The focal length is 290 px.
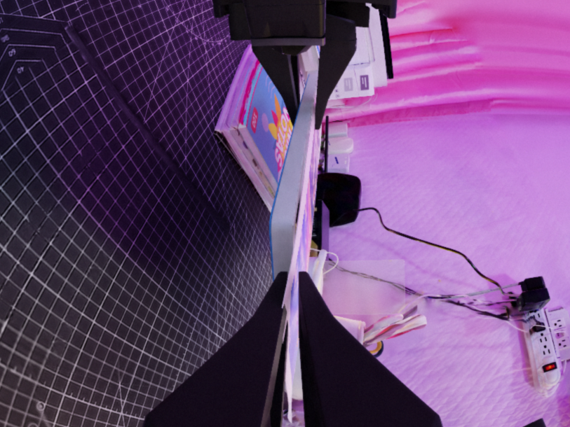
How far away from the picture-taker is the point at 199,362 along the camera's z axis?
0.24 metres

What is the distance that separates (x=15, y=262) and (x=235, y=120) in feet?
0.76

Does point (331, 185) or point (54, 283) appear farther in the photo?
point (331, 185)

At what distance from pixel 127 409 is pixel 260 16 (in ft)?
0.77

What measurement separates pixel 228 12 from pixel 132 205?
13.7 centimetres

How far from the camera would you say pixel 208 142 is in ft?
0.88

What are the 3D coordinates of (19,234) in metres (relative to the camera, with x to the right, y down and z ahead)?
(-0.128, 0.013, 0.101)

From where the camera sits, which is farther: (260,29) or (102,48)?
(102,48)

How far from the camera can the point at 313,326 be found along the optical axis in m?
0.07

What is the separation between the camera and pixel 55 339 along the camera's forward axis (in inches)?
4.48

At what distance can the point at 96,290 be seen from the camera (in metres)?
0.15

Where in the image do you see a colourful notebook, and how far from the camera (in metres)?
(242, 142), 0.290 metres

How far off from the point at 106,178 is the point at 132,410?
16.0cm

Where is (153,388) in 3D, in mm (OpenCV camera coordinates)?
(-98, 133, 180)

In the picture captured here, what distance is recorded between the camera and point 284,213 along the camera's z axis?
108 mm

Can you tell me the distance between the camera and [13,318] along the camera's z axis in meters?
0.09

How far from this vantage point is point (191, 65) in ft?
0.77

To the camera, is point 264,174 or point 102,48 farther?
point 264,174
